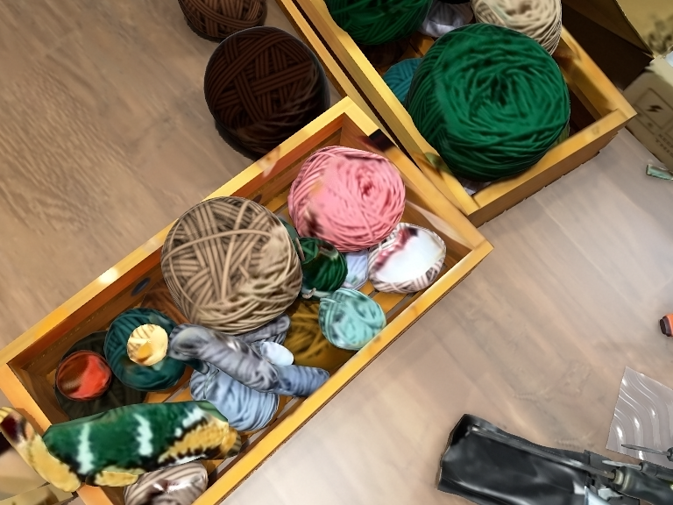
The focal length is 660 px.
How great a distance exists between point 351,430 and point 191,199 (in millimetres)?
302

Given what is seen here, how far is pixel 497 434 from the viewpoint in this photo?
65.1cm

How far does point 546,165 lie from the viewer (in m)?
0.656

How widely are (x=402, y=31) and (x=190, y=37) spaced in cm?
26.7

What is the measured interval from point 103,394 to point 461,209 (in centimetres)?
38.1

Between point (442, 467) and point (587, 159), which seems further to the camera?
point (587, 159)

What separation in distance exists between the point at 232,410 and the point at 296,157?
0.851ft

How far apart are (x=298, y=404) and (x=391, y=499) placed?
128 millimetres

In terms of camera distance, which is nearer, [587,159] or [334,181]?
[334,181]

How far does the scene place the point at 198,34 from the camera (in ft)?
2.598

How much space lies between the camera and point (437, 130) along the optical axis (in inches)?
24.84

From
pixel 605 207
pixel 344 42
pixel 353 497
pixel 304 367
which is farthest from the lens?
pixel 605 207

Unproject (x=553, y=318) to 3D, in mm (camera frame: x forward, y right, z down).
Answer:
(708, 234, 71)

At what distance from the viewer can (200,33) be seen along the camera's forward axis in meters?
0.792

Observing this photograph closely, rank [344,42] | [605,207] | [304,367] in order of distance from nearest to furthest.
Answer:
[304,367] → [344,42] → [605,207]

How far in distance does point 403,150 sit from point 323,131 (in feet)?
0.307

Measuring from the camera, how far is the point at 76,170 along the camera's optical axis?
0.727 meters

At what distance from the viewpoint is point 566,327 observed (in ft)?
2.315

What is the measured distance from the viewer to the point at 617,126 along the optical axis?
2.237ft

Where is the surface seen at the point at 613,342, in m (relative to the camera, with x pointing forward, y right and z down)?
(0.704, 0.297, 0.096)

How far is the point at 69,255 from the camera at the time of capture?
2.285 ft

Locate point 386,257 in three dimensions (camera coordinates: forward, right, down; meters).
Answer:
(0.666, 0.051, 0.005)

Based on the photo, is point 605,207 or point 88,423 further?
point 605,207
